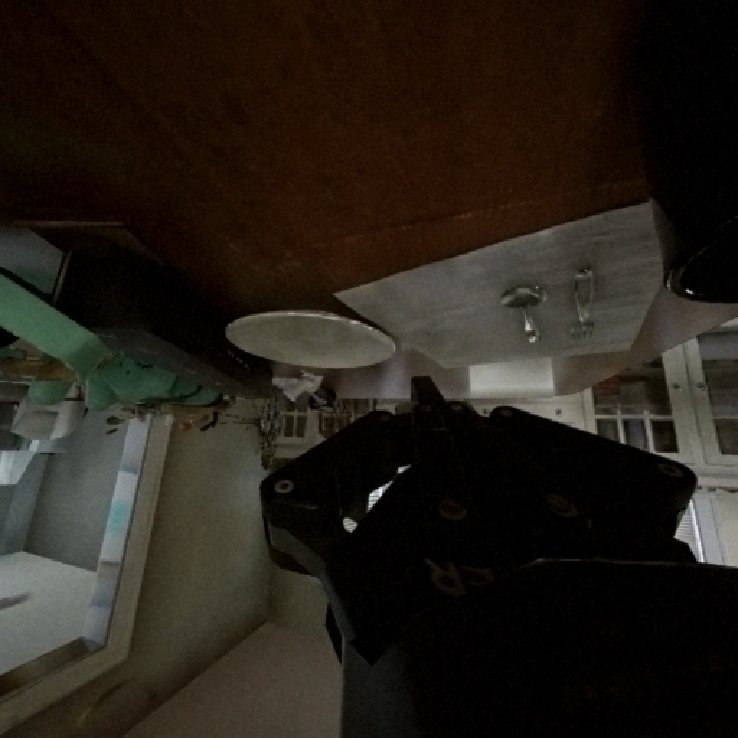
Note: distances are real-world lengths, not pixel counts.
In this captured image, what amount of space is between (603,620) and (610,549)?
4.7 centimetres

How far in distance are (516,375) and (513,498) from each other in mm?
636

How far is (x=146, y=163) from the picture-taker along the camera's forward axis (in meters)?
0.18

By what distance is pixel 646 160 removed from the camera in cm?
11.3

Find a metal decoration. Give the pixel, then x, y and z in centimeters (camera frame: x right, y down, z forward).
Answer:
(270, 450), at (-24.9, 20.5, 77.7)

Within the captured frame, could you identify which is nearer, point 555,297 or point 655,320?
point 555,297

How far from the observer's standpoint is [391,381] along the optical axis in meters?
0.77

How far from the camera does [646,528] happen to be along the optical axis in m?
0.07

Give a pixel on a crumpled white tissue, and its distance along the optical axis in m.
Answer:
[306,381], 0.728 m

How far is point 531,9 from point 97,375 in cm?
64.1

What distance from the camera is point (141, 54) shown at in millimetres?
130

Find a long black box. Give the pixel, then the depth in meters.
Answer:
(157, 327), 0.284 meters

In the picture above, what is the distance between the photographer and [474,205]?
20.3 cm

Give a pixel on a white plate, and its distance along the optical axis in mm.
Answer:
[278, 338], 452 mm

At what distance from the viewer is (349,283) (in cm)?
30.7

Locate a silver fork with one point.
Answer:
(587, 286)

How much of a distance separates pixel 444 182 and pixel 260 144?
0.11 meters

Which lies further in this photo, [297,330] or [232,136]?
[297,330]

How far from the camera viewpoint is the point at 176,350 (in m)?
0.33

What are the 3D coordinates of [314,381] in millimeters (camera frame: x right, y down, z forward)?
(-128, 29, 731)

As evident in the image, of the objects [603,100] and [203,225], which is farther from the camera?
[203,225]

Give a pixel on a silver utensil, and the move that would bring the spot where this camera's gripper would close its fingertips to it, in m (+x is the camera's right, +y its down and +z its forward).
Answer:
[518, 297], offset (0.124, -0.086, 0.141)

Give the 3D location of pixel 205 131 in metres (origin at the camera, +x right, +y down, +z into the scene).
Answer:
(-0.086, -0.124, 0.162)
